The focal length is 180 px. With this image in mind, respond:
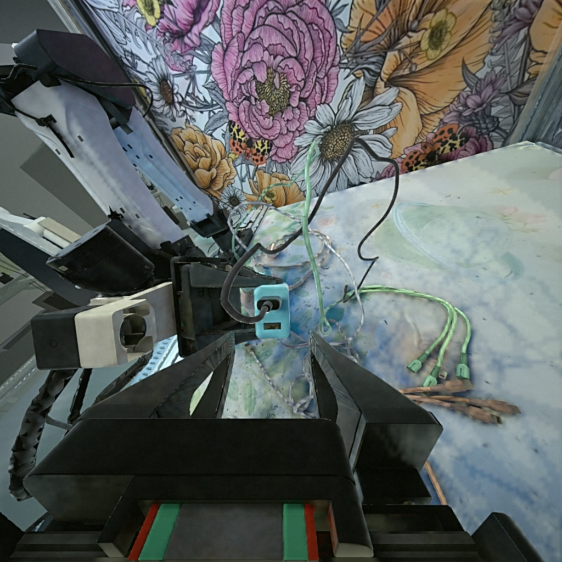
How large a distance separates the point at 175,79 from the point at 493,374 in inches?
37.11

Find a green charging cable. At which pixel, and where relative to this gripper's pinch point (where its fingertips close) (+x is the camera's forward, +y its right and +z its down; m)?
(320,303), offset (0.027, 0.041, -0.023)

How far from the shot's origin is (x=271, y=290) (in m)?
0.132

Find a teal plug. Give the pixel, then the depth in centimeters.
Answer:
(278, 319), 13.3 centimeters

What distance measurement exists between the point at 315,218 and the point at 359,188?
0.180 m

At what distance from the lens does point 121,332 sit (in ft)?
0.329

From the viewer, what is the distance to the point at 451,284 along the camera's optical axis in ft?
0.869

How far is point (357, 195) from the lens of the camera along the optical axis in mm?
541

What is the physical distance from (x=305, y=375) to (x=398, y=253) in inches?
11.11

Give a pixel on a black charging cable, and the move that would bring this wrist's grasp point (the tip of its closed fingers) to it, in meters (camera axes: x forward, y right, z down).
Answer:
[338, 168], offset (-0.006, 0.045, -0.117)

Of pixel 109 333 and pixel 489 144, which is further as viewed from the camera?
pixel 489 144

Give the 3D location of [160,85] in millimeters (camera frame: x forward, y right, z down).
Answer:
(547, -370, -599)

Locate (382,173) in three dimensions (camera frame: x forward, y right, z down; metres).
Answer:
(0.589, 0.337, -0.355)

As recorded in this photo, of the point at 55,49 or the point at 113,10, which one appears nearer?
the point at 55,49

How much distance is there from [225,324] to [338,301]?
17.9 centimetres

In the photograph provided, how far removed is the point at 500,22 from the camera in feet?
1.174

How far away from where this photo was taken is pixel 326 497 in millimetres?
33

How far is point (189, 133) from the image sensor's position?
62.5cm

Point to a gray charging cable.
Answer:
(309, 414)

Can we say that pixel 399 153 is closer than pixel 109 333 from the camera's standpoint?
No

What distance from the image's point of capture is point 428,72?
0.421 meters
